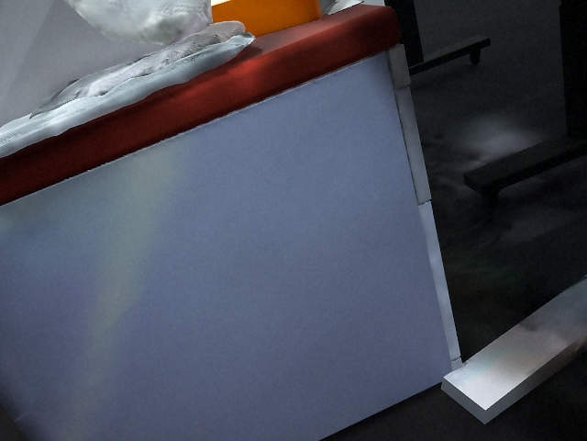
Need depth of point column 77, row 288 from the camera. Use a full sentence.

The z-distance from the camera to point column 77, row 288 is 24.7 in.

What's the spatial distance between point column 77, row 288 and point column 145, row 34? Use a full sentence.

The estimated distance from point column 145, row 34 to point column 77, row 288 is 11.1 in.

Figure out whether point column 440, row 380 or point column 577, row 3 is nearer the camera. Use a full sentence.

Measured from the camera, the closer of point column 577, row 3 and point column 440, row 380 is point column 440, row 380.

Point column 102, row 114 is how far from the camera? Use a full sentence.

Looking through the camera, point column 102, row 114 is about 22.3 in away.

